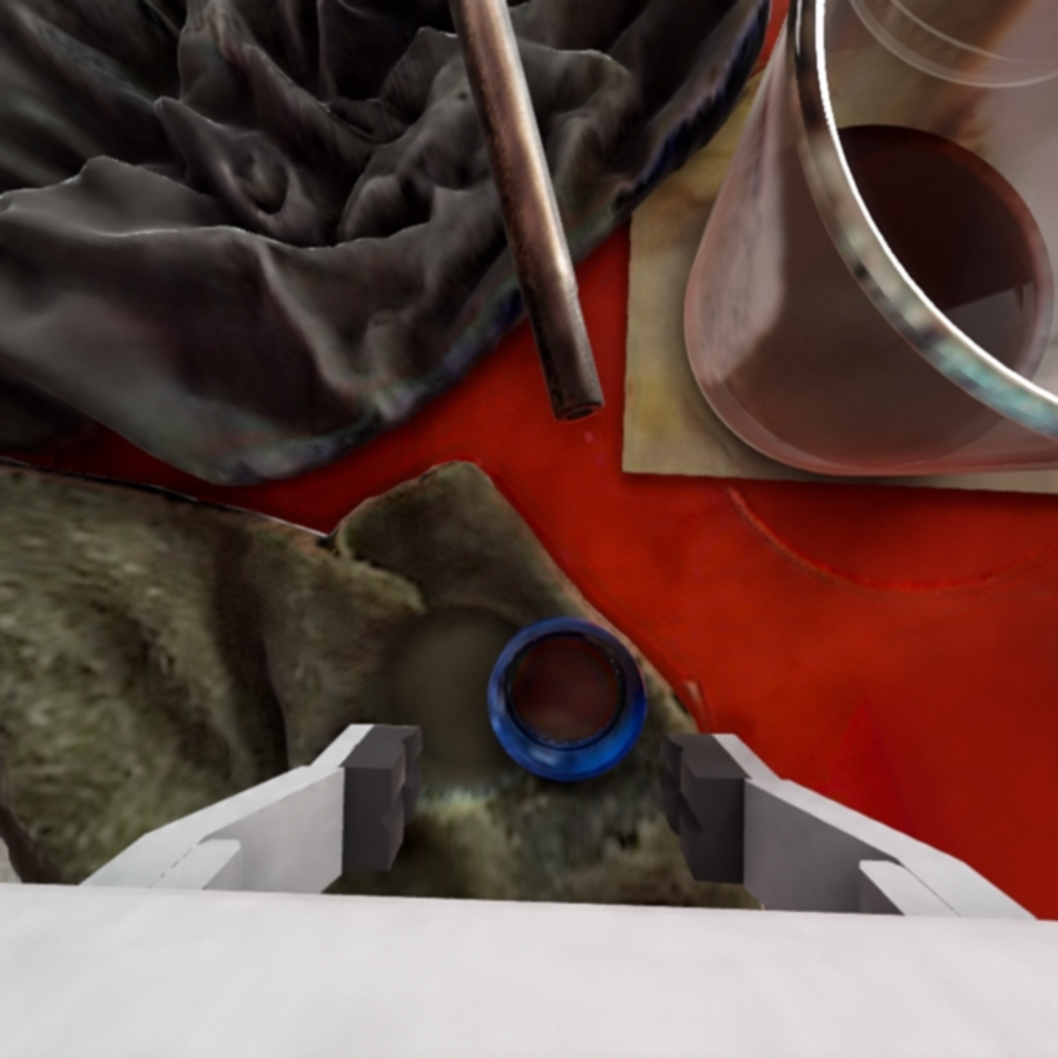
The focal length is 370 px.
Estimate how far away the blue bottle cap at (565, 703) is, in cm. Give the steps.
Actual size ≈ 4.1 cm
Endpoints: (531, 771), (603, 628)
Size in pixels = √((603 - 531)² + (771 - 628)²) = 160 px
Distance = focal length × actual size / size in pixels = 370 × 4.1 / 160 = 9.5 cm
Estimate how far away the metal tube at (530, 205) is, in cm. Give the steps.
Actual size ≈ 1.2 cm
Endpoints: (501, 213), (555, 200)
Size in pixels = √((555 - 501)² + (213 - 200)²) = 56 px
Distance = focal length × actual size / size in pixels = 370 × 1.2 / 56 = 7.9 cm
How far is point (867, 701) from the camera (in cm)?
10.9
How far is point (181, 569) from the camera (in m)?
0.10
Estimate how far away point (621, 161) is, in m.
0.11
